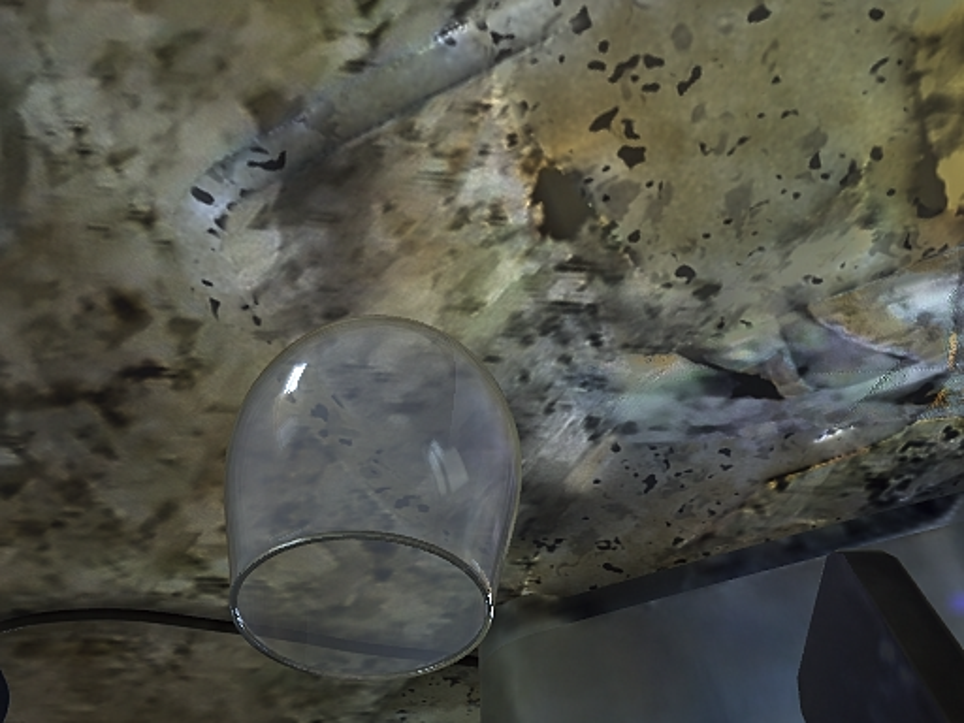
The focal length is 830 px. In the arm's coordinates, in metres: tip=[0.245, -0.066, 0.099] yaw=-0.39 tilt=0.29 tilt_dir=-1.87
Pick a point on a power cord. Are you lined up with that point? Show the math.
Power cord: at (63, 614)
Going straight down, the gripper lands at: (432, 69)
Offset right in the image: about -0.168 m
Offset up in the image: about -0.234 m
Image right, in the arm's axes = (cos(yaw), sin(yaw)) = (cos(-0.39), sin(-0.39)) = (0.925, -0.380)
Image up, in the arm's axes = (-sin(yaw), cos(yaw)) = (0.380, 0.925)
Move = offset right * image right + offset up * image up = -0.168 * (0.925, -0.380) + (-0.234) * (0.380, 0.925) = (-0.244, -0.153) m
New position = tip + move = (0.245, -0.066) + (-0.244, -0.153) = (0.001, -0.219) m
Distance to move = sqrt((-0.244)^2 + (-0.153)^2) = 0.288 m
Lined up (within 0.02 m)? 0.288 >= 0.02, so no
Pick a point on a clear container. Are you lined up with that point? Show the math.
Clear container: at (343, 439)
Going straight down, the gripper lands at: (432, 69)
Offset right in the image: about -0.023 m
Offset up in the image: about -0.066 m
Image right, in the arm's axes = (cos(yaw), sin(yaw)) = (cos(-0.39), sin(-0.39)) = (0.925, -0.380)
Image up, in the arm's axes = (-sin(yaw), cos(yaw)) = (0.380, 0.925)
Move = offset right * image right + offset up * image up = -0.023 * (0.925, -0.380) + (-0.066) * (0.380, 0.925) = (-0.046, -0.052) m
New position = tip + move = (0.245, -0.066) + (-0.046, -0.052) = (0.199, -0.118) m
Distance to move = sqrt((-0.046)^2 + (-0.052)^2) = 0.069 m
Lined up (within 0.02 m)? 0.069 >= 0.02, so no
